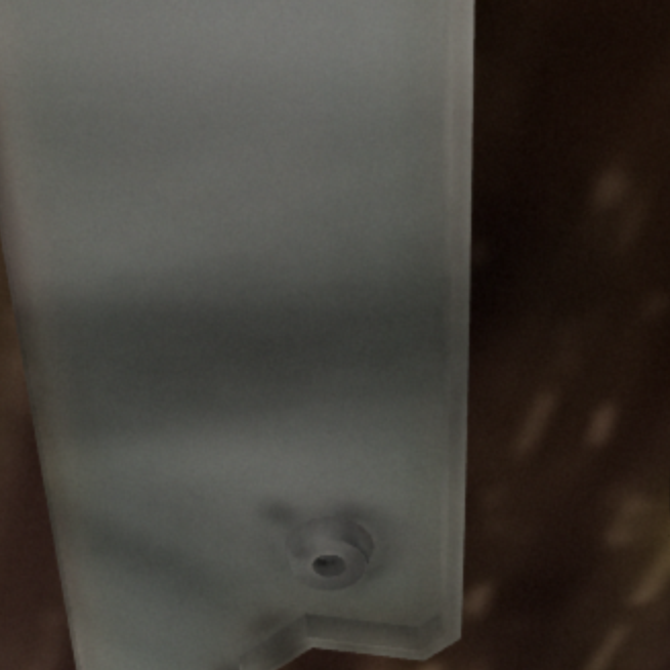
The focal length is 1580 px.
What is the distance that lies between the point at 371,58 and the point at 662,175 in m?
0.053

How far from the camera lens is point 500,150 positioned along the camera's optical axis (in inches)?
5.06

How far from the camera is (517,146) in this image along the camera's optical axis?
0.129 metres

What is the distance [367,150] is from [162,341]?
0.019 m

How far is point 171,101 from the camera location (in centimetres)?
8.8

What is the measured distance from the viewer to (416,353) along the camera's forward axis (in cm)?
10.1

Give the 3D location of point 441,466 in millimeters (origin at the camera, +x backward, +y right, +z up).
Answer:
(-108, 7, -9)

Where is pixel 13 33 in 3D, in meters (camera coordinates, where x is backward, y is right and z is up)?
(-0.086, -0.018, 0.016)

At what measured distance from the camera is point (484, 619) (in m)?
0.168

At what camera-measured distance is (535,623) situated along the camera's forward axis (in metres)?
0.170

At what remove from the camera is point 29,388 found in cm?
10.3

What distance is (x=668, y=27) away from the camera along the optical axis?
0.123 metres

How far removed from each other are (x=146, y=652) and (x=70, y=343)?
0.031 meters

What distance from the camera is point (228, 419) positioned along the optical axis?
0.105 metres

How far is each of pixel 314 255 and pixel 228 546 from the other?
0.027 metres

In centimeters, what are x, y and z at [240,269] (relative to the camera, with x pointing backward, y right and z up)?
(-9.6, -0.6, 0.4)
